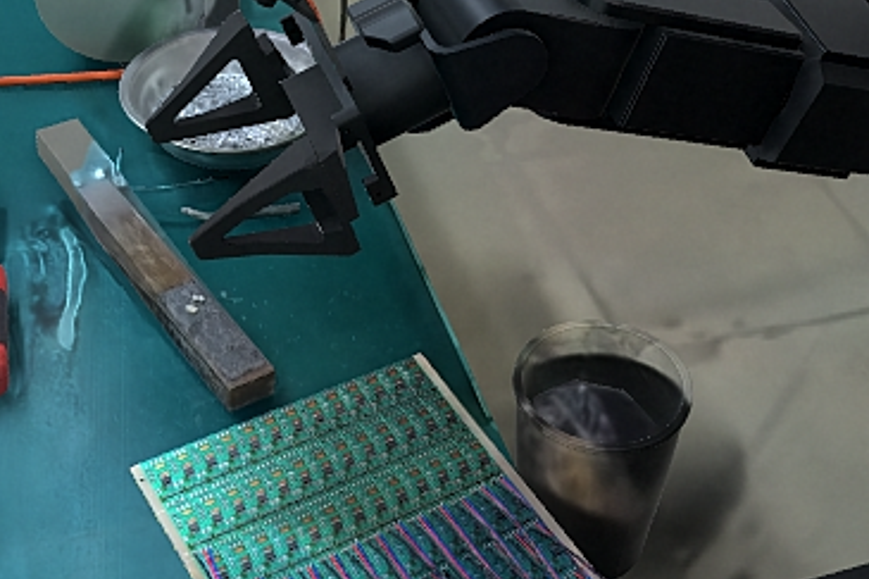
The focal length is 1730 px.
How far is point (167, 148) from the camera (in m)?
1.052
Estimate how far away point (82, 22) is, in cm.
111.1
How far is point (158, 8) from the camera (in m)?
1.115
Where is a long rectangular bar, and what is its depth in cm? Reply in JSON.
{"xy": [124, 225], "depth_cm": 97.9}
